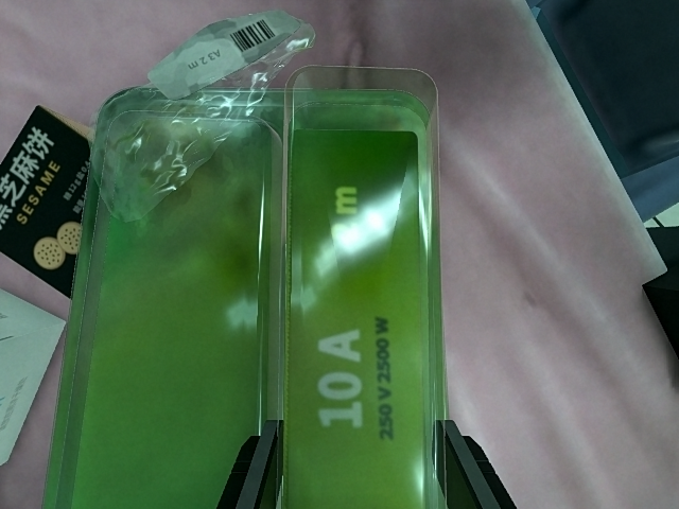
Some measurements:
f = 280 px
Query: From the camera, how far is the spot at (665, 86)?
Result: approx. 11.2in
Query: For the spot at (597, 9) and the spot at (459, 317), which is farther from the camera?
Result: the spot at (597, 9)
Query: Now find how far the spot at (665, 86) is from the spot at (675, 14).
Result: approx. 2.5in
